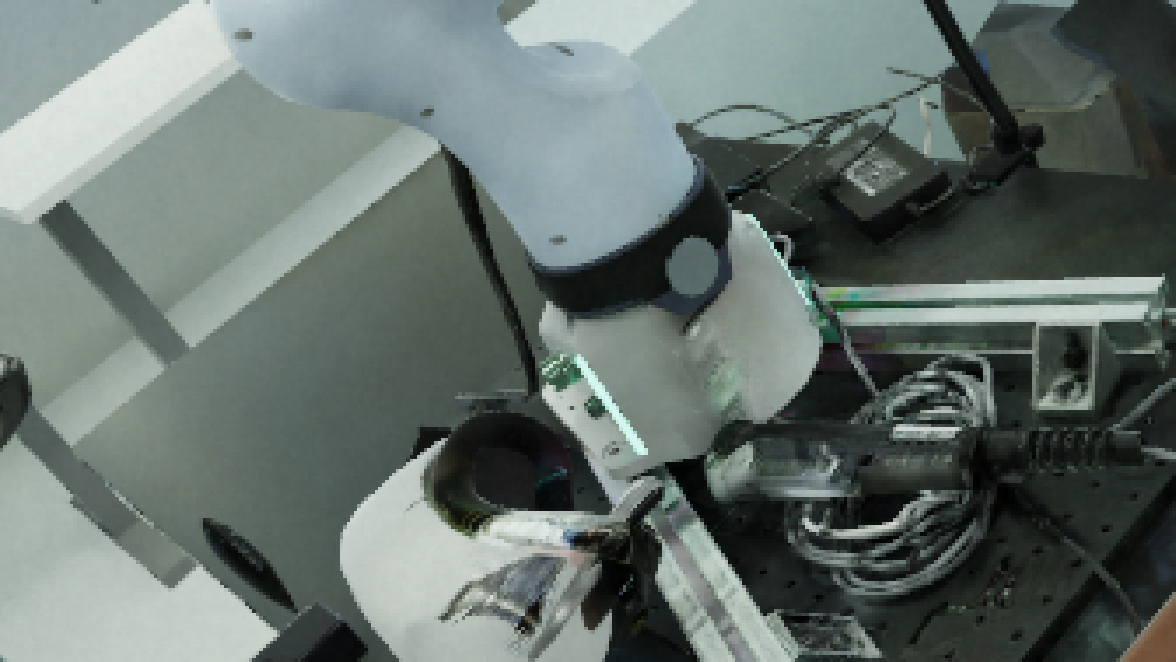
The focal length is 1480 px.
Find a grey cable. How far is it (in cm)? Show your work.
Position in the image: (841, 555)
Endpoints: (794, 552), (979, 540)
Size in pixels = sqrt((979 - 794)^2 + (552 - 540)^2) = 185 px
Physical size ≈ 10.1 cm
Distance = focal length * physical size / size in pixels = 1480 * 10.1 / 185 = 80.8 cm
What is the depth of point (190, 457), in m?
1.396
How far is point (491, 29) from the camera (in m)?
0.757
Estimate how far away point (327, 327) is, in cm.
148.5
